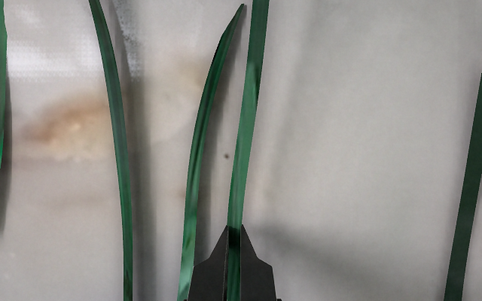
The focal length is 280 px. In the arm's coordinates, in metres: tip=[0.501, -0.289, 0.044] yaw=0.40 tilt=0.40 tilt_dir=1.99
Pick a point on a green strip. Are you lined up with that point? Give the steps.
Green strip: at (99, 25)
Where the gripper would land: (235, 220)
Error right in the image ~ -0.068 m
Error up in the image ~ 0.101 m
Image right, in the arm's axes = (cos(yaw), sin(yaw)) = (cos(0.40), sin(0.40)) = (0.921, 0.389)
Image up, in the arm's axes = (-sin(yaw), cos(yaw)) = (-0.389, 0.921)
Move = error right * image right + error up * image up = -0.068 * (0.921, 0.389) + 0.101 * (-0.389, 0.921) = (-0.102, 0.067) m
New position = tip + move = (0.501, -0.289) + (-0.102, 0.067) = (0.399, -0.222) m
Length of the move = sqrt((-0.102)**2 + 0.067**2) = 0.122 m
Lined up (within 0.02 m)? 0.122 >= 0.02, so no
